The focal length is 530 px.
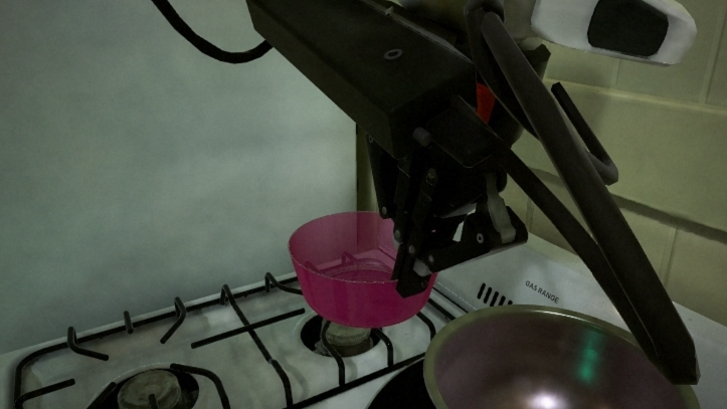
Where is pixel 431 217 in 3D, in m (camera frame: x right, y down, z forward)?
(0.040, 0.008, 0.308)

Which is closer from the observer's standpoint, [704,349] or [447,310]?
[704,349]

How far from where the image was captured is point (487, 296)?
616 mm

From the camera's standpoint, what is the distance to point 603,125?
0.506 m

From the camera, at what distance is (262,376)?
0.582 metres

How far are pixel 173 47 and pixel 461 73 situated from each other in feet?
1.774

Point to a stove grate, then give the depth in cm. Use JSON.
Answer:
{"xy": [18, 403], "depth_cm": 48.1}

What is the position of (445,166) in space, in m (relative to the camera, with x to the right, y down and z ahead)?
(0.045, -0.021, 0.287)

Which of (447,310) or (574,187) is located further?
(447,310)

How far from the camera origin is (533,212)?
2.069 feet

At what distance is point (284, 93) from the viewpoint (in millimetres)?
718

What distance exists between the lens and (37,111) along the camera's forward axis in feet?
1.881

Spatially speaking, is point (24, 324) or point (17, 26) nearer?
point (17, 26)

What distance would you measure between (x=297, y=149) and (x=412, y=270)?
45.3cm

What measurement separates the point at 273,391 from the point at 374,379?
0.364 feet

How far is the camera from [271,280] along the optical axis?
670mm

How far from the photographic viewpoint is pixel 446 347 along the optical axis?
41.1 cm

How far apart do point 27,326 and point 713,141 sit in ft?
2.450
